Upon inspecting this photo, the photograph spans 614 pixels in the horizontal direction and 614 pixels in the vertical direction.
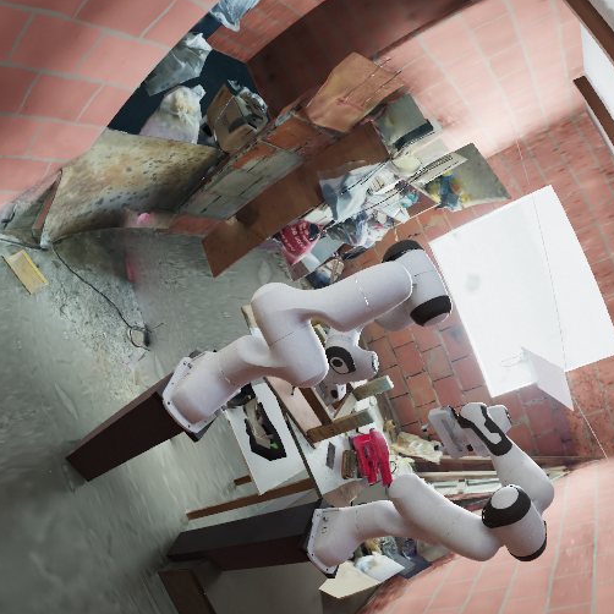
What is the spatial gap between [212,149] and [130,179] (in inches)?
17.09

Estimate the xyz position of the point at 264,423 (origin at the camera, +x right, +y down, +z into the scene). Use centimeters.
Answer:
(-15.1, 40.7, 154.9)

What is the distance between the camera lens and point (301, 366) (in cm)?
98.2

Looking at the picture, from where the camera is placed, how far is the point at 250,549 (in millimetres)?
1425

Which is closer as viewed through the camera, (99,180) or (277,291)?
(277,291)

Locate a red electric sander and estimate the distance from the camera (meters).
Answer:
(369, 445), 1.559 meters

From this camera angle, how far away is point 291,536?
1.295 m

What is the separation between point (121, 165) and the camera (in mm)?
1968

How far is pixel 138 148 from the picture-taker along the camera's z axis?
1.926 meters

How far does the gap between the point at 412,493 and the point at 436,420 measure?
1.168 feet

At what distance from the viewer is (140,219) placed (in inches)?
92.71

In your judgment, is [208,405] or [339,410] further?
[339,410]

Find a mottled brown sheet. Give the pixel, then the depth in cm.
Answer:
(100, 196), 205.9 cm

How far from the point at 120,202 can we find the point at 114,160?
1.066 feet

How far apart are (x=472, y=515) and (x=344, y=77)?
5.838 ft

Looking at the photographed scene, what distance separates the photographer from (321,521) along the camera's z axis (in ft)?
4.197

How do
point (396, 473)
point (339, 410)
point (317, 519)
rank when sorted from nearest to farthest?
point (317, 519), point (339, 410), point (396, 473)

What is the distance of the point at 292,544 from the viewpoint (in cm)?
131.7

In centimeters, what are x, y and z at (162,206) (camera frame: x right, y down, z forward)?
(-79.2, -58.2, 240.2)
